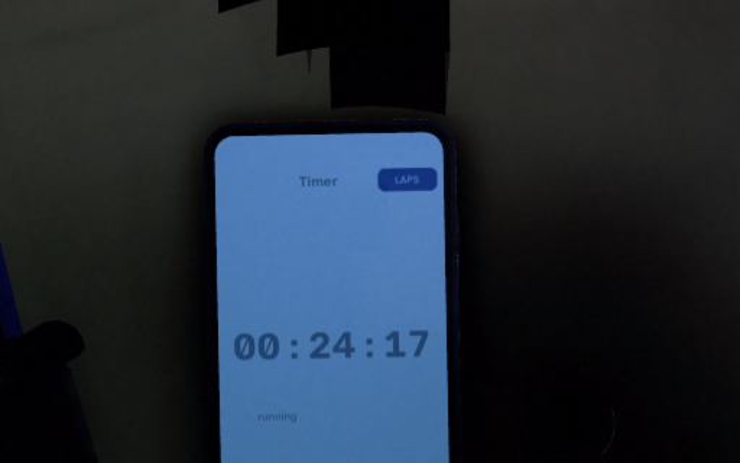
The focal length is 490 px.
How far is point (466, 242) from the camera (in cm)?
16.2
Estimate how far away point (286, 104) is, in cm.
16.2
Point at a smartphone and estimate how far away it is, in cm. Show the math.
Location: (301, 235)
Endpoints: (206, 294), (458, 290)
Size in the image = sqrt((458 - 206)**2 + (294 - 290)**2) = 252 px
Physical size ~ 7.8 cm
Depth = focal length * physical size / size in the image = 490 * 7.8 / 252 = 15.2 cm
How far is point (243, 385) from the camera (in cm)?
15.2
